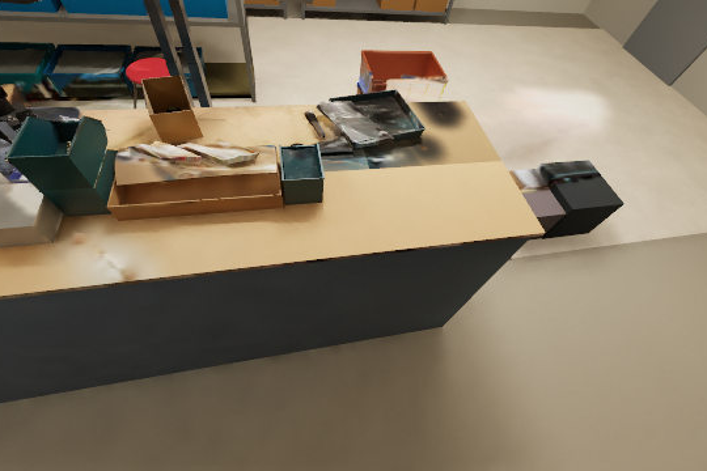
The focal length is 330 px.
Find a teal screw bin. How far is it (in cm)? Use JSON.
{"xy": [100, 195], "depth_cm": 91.7}
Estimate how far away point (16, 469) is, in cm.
140.0
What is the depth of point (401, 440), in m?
1.63
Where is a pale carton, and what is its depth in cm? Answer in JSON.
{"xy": [28, 225], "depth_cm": 83.8}
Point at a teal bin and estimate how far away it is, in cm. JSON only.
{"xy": [312, 194], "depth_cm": 105.7}
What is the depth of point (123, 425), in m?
1.53
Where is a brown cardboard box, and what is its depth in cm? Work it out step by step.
Pixel: (163, 100)
Edges: (158, 77), (181, 141)
Size in the image = sqrt((181 - 158)**2 + (141 - 77)**2) = 68 px
True size ~ 23.5 cm
Distance = focal length * true size / size in the image = 330 * 23.5 / 68 = 114.0 cm
